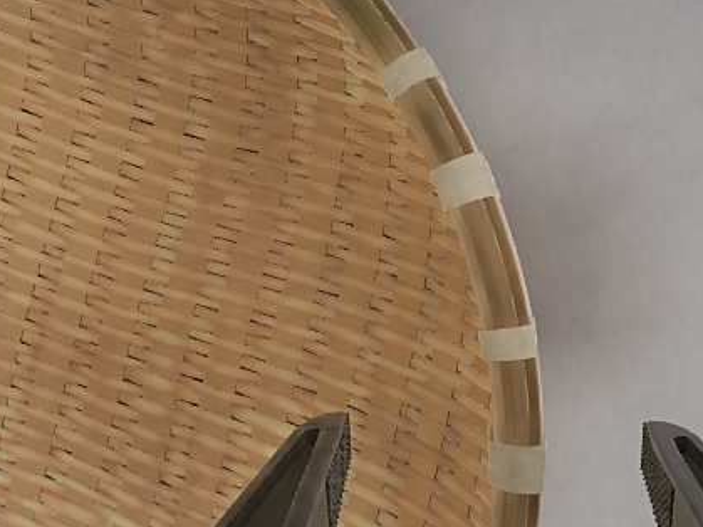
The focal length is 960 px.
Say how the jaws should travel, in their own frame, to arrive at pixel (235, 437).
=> 7.0 centimetres left; 4.4 centimetres down; 8.1 centimetres forward
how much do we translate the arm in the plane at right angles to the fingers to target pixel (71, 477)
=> 12.0 centimetres left; 6.0 centimetres down
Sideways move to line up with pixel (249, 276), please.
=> 6.5 centimetres left
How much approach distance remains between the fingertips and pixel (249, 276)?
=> 9.5 centimetres
